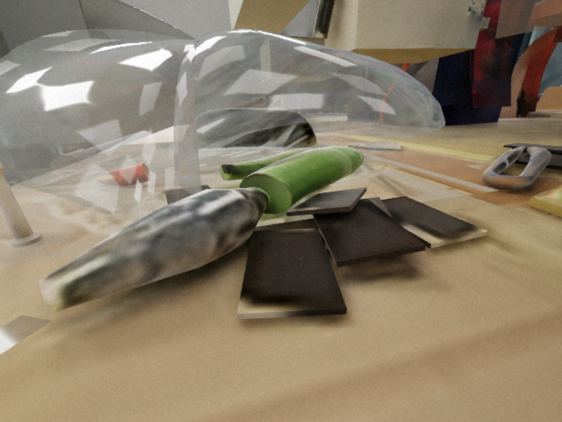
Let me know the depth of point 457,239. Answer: Around 73 millimeters
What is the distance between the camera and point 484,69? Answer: Around 384 millimeters
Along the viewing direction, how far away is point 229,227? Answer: Around 65 millimeters
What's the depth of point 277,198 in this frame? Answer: Around 88 millimeters
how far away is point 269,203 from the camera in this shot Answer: Around 91 millimeters
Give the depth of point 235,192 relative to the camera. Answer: Around 77 millimeters
